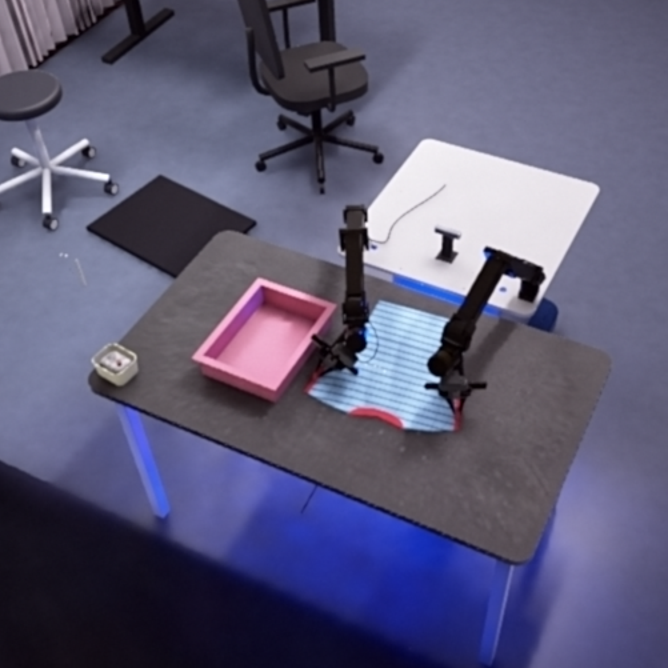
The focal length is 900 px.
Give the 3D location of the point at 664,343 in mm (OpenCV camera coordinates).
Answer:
(1350, 38, 3638)

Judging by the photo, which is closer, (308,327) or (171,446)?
(308,327)

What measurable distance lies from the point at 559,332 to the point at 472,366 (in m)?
1.22

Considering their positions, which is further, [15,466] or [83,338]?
[83,338]

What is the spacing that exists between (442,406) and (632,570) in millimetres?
1006

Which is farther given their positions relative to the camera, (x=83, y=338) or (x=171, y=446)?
(x=83, y=338)

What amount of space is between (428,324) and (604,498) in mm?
997

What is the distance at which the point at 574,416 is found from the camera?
247.1cm

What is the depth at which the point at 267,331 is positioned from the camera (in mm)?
2742

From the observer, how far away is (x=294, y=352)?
8.781 feet

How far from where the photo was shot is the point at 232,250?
3013 mm

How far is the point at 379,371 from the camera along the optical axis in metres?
2.61

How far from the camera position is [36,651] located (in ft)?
9.37

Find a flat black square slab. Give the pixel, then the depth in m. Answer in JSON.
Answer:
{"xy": [178, 260], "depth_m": 4.067}

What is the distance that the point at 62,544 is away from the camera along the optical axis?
3121mm

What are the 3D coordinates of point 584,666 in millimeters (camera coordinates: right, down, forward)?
(775, 1027, 2735)

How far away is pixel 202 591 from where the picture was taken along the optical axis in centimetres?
297.3

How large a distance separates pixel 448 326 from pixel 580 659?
47.08 inches

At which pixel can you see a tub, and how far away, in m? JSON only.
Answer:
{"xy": [250, 352], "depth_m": 2.684}
